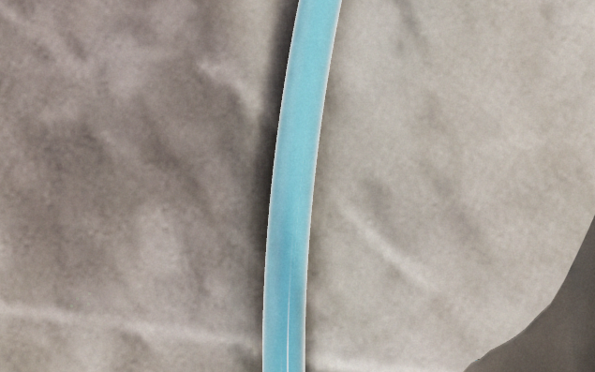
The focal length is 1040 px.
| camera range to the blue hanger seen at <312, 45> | 5.5in |
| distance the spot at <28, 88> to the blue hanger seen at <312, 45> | 1.7in |
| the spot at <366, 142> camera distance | 5.9in |
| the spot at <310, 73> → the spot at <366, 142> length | 0.6in |
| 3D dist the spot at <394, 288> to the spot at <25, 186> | 2.1in |
